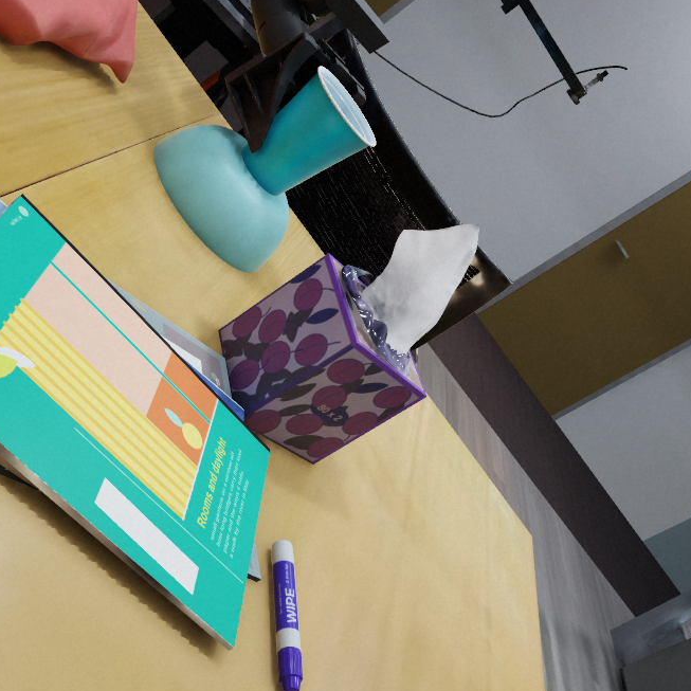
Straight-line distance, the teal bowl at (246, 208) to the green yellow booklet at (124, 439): 38.0 cm.
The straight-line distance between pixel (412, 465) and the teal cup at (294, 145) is 40.3 cm.
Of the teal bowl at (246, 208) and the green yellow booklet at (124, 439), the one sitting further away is the teal bowl.
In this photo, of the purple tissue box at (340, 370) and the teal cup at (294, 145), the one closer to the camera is the purple tissue box.
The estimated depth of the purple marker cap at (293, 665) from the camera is 59.7 cm.
